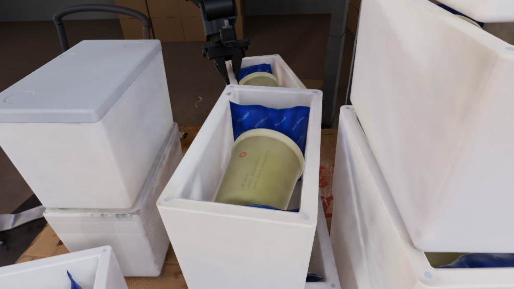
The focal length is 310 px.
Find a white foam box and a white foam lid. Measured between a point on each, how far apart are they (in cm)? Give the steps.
White foam box: at (74, 174), depth ≈ 41.9 cm
White foam lid: at (78, 97), depth ≈ 38.1 cm
Gap across the image ≈ 10.2 cm
Depth gap = 41.9 − 38.1 = 3.8 cm
Total distance = √(gap across the image² + depth gap²) = √(10.2² + 3.8²) = 10.9 cm
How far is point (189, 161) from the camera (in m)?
0.331
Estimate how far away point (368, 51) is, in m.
0.339
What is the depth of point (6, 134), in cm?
38.1
